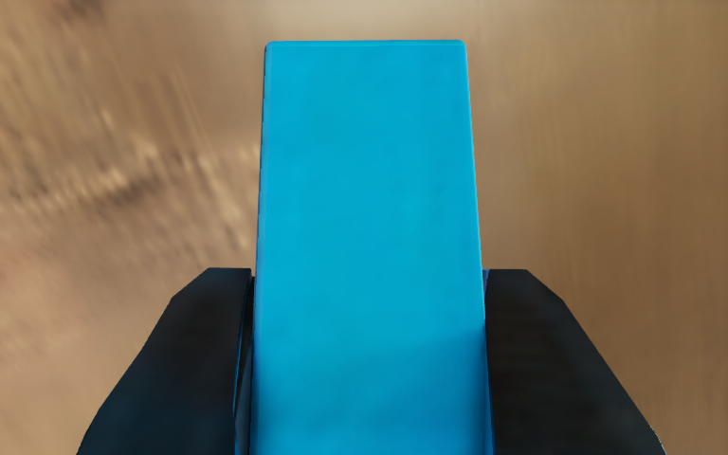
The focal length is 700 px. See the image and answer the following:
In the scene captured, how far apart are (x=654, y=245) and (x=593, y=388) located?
146mm

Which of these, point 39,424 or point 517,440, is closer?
point 517,440

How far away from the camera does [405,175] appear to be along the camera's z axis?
0.096 metres

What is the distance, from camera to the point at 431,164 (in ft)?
0.317

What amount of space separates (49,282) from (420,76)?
0.097m

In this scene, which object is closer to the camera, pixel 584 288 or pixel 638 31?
pixel 638 31

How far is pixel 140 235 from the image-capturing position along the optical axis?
154 millimetres

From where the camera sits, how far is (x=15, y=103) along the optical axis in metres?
0.135

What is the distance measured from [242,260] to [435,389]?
88mm

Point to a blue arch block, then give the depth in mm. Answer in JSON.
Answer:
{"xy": [368, 266], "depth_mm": 92}

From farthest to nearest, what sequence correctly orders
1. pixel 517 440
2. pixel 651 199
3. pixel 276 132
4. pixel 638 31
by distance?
pixel 651 199
pixel 638 31
pixel 276 132
pixel 517 440

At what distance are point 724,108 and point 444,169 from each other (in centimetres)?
14.1

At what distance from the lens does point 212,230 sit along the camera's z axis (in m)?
0.160

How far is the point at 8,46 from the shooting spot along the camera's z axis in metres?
0.131

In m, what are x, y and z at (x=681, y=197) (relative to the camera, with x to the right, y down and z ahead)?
(0.095, -0.009, 0.208)

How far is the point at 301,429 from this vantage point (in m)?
0.085

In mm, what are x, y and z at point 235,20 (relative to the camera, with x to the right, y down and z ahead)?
(-26, -43, 143)

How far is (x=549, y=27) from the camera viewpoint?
6.68 inches
